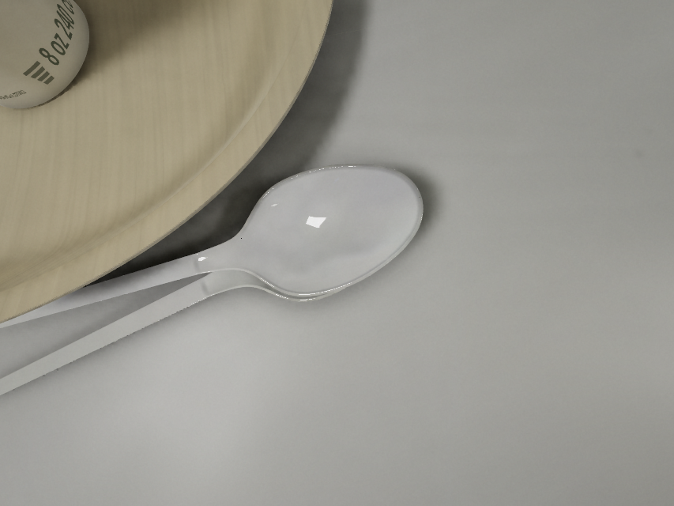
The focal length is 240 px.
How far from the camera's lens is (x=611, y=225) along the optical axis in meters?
0.09

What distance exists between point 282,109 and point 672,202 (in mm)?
123

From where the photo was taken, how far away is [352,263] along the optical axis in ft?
0.24

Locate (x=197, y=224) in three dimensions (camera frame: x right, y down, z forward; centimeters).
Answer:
(-5.4, -1.1, 8.7)

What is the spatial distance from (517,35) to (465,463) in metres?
0.14

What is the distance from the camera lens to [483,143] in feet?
0.30

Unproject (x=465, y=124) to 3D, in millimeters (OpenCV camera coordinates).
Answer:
(44, -45, 91)

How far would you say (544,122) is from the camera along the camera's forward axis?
0.300ft

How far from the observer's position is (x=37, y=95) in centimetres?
8.3

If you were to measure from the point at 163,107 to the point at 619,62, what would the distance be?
162 mm

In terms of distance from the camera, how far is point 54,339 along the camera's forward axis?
0.08 metres

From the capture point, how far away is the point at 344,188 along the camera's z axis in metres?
0.07

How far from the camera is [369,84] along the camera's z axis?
93 mm

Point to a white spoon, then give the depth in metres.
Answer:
(357,234), 0.076 metres

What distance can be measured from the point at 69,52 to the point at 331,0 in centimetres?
10.1
